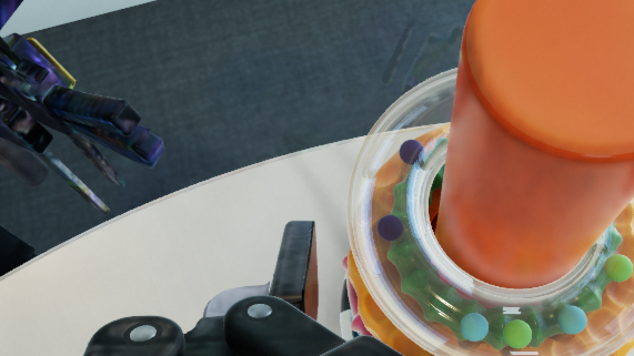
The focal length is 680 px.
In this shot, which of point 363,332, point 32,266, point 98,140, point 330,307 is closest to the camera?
point 363,332

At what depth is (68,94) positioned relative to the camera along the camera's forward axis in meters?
0.467

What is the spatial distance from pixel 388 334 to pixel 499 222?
0.063 metres

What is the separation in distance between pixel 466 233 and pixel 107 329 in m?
0.078

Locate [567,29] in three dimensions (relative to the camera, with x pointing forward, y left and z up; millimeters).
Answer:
(105, -40, 24)

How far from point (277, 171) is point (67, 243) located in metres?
0.099

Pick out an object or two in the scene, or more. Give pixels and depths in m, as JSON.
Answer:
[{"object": "clear ring", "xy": [631, 260], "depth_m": 0.152}]

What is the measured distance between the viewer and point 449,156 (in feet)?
0.455

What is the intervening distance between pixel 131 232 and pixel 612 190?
0.242m

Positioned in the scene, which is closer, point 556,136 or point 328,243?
point 556,136

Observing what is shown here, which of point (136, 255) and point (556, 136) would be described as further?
point (136, 255)

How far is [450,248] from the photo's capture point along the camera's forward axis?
0.554 feet

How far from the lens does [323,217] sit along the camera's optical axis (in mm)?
304

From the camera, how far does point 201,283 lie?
297mm

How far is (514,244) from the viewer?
0.448 ft

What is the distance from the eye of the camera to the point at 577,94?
0.100 metres

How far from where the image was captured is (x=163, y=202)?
0.314 m

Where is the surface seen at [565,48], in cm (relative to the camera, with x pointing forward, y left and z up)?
(10.4, -3.9, 2.0)
